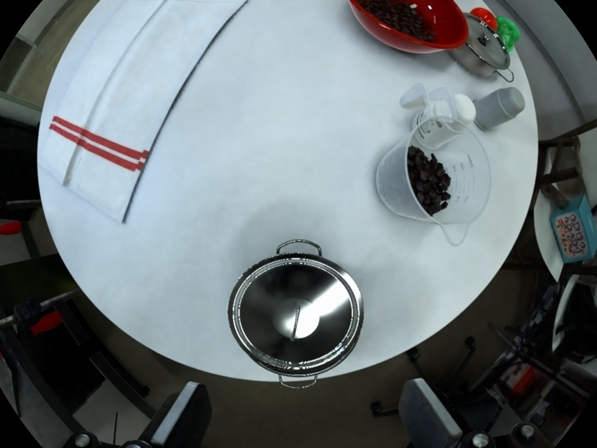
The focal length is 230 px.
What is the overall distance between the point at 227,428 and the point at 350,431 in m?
0.77

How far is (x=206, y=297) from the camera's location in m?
0.23

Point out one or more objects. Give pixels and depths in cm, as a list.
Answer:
- white towel [125, 53]: 20.6 cm
- clear cup [394, 185]: 16.6 cm
- teal box [561, 220]: 51.8 cm
- grey container [503, 107]: 16.4 cm

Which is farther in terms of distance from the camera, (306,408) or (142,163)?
(306,408)

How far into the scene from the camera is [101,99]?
0.694 feet

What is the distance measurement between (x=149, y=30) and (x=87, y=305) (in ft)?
5.18

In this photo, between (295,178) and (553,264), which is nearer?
(295,178)

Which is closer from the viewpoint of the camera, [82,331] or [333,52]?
[333,52]

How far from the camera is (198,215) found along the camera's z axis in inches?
8.89

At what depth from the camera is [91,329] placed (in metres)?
0.95

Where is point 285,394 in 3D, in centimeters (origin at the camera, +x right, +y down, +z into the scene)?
(-6.8, 90.0, 101.0)

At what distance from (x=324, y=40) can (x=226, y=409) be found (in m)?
1.58

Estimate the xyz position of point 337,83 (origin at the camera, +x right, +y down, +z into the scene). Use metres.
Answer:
(0.042, -0.151, 0.218)

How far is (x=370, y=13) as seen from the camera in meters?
0.20

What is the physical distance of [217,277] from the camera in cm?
22.9

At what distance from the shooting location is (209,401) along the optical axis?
7.4cm

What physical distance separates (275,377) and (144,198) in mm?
257

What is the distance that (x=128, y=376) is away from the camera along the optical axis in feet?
3.14
